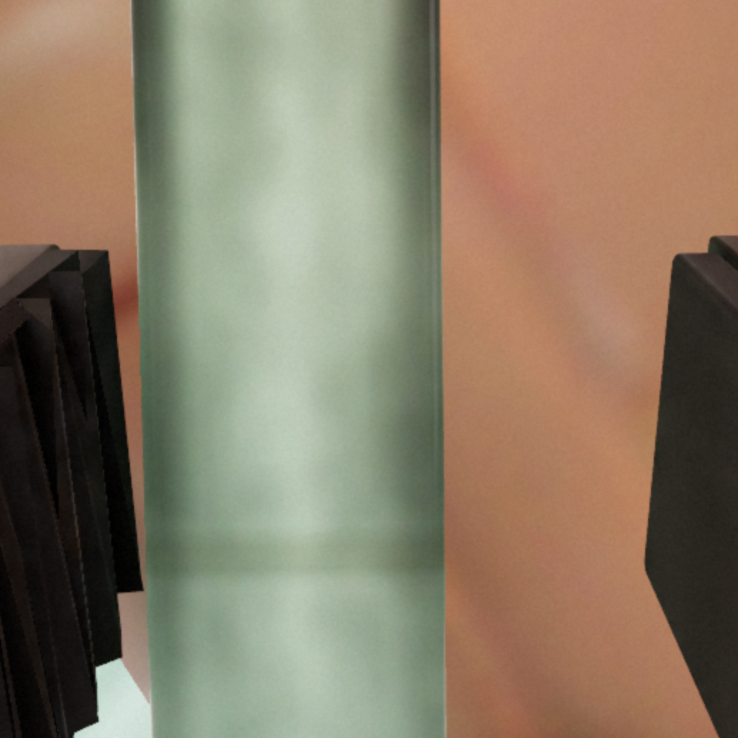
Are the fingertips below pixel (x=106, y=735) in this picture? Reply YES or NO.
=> NO.
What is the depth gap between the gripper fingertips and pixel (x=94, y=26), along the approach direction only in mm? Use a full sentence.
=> The along-axis distance from the fingertips to pixel (x=94, y=26) works out to 53 millimeters.
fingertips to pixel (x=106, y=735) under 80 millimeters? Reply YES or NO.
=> YES.
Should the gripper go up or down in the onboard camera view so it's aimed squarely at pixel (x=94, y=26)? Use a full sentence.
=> In my own camera frame, to point at pixel (x=94, y=26) I have to go up.
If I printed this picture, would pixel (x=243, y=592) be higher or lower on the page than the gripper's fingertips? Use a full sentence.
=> In the picture, pixel (x=243, y=592) appears lower than the gripper's fingertips.
